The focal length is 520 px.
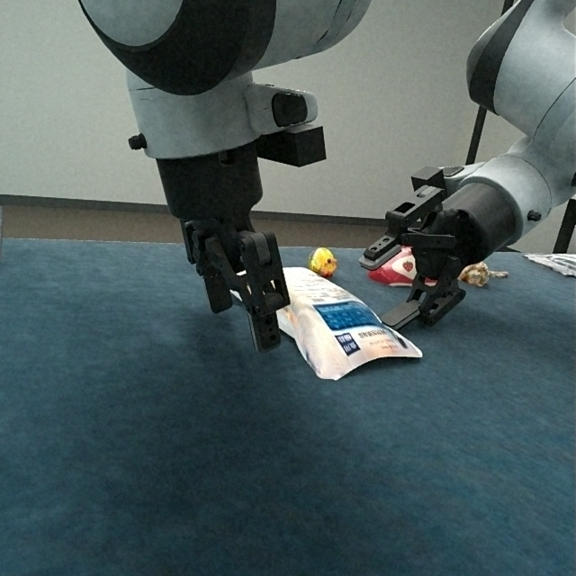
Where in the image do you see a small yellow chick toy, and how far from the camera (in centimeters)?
[319,258], 67.1 centimeters

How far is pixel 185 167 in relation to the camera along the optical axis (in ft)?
1.19

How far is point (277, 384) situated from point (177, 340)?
0.333 feet

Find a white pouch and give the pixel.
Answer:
(337,327)

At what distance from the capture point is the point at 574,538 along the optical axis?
0.915ft

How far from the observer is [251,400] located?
364 millimetres

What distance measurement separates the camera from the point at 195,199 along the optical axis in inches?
14.65

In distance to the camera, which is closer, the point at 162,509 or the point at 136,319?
the point at 162,509

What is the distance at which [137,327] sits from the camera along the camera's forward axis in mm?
453

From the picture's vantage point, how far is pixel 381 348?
0.45 meters

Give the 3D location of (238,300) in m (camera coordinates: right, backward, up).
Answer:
(-0.052, -0.555, -0.013)

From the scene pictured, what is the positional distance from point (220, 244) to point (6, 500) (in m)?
0.22

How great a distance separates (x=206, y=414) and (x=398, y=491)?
0.13 metres

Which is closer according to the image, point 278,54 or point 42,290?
point 278,54

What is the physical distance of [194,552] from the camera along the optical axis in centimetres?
23.4

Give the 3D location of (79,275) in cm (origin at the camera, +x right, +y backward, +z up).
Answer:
(-22.2, -55.5, 1.3)

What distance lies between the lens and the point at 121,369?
1.247 ft

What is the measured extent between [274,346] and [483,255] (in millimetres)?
252

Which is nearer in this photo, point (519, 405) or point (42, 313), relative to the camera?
point (519, 405)
